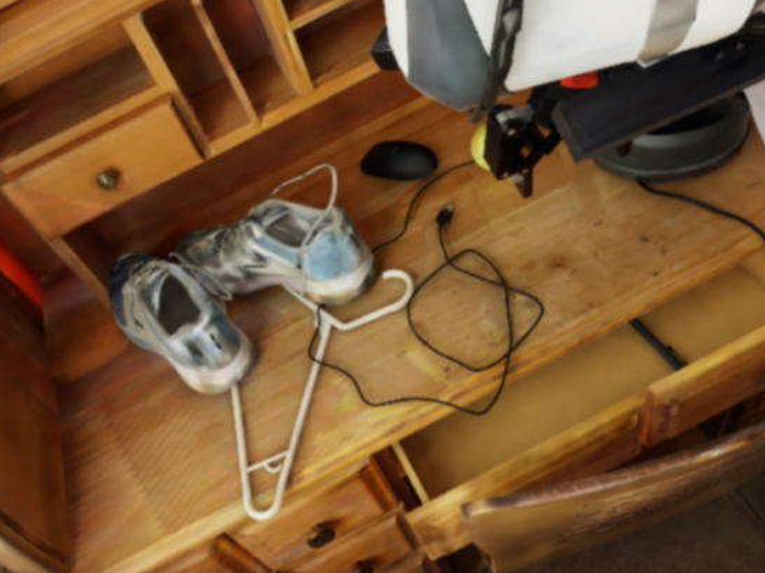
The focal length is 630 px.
[request] The small drawer @ 82,182 width? A rough figure will do.
[reply] It's about 3 in across.
[request] what length is the small drawer @ 82,182
A rough figure will do.
[reply] 8 in.
[request] Estimate the true distance between the wooden chair @ 513,523 and the grey blue sneaker @ 164,310. A rough figure will do.
[reply] Around 19 in.
